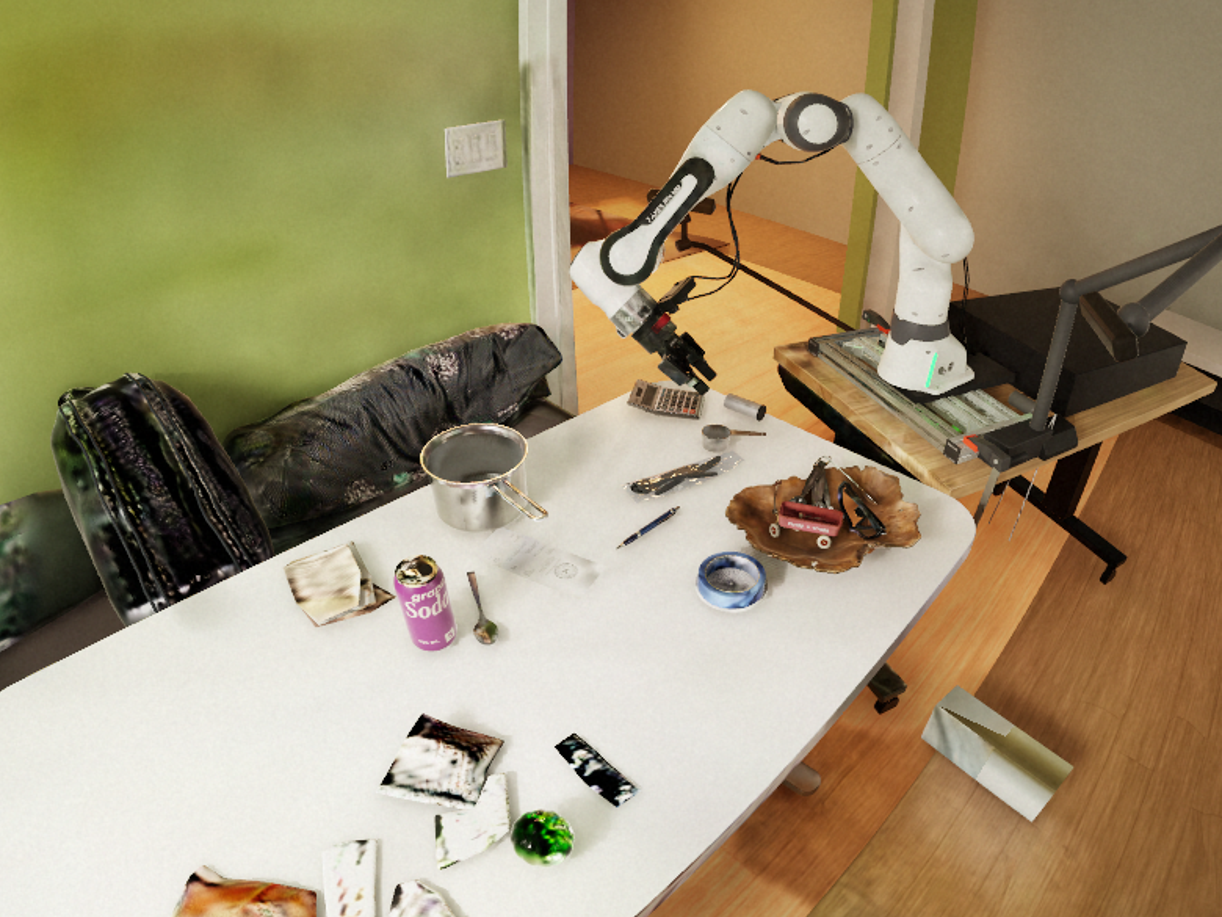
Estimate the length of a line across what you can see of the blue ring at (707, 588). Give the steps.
Physical size ≈ 9.3 cm
Opposite edges: (697, 580), (764, 580)
Size in pixels = 764 - 697 = 67 px
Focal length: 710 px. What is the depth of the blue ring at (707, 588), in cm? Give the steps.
Distance = focal length × physical size / size in pixels = 710 × 9.3 / 67 = 98.6 cm
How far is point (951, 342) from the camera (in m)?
1.409
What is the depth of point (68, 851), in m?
0.447
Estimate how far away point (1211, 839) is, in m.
1.164
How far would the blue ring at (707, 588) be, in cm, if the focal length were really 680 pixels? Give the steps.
Distance = focal length × physical size / size in pixels = 680 × 9.3 / 67 = 94.4 cm
